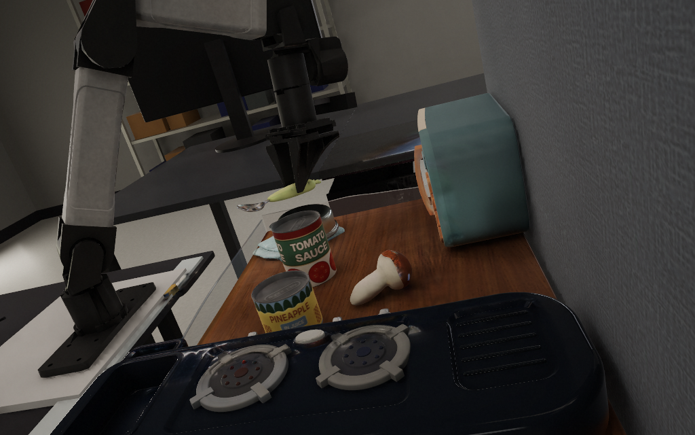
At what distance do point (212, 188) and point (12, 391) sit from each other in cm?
57.9

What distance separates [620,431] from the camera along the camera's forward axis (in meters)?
0.352

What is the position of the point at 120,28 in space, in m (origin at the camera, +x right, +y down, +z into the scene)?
(-0.276, -0.229, 0.629)

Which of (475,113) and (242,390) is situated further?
(475,113)

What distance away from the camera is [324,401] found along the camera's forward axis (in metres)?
0.397

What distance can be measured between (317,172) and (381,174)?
0.206 metres

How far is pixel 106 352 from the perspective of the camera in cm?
64.8

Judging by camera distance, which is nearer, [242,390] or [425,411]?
[425,411]

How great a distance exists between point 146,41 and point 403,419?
1.453 m

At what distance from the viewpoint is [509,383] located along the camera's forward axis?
363mm

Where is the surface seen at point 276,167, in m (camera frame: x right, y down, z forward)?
(-0.111, -0.078, 0.808)

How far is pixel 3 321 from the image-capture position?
873 mm

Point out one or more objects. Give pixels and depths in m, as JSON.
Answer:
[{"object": "tomato sauce can", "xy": [301, 236], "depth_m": 0.646}, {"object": "spoon", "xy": [276, 196], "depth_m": 0.779}, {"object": "teal toy microwave", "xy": [470, 202], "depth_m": 0.616}, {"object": "toy mushroom", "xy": [389, 268], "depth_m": 0.577}]

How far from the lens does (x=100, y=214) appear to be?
26.05 inches

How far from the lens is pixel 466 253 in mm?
645

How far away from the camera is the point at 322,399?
400 millimetres

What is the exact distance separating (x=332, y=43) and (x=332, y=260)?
35.7cm

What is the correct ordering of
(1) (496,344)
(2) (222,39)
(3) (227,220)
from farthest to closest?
(3) (227,220), (2) (222,39), (1) (496,344)
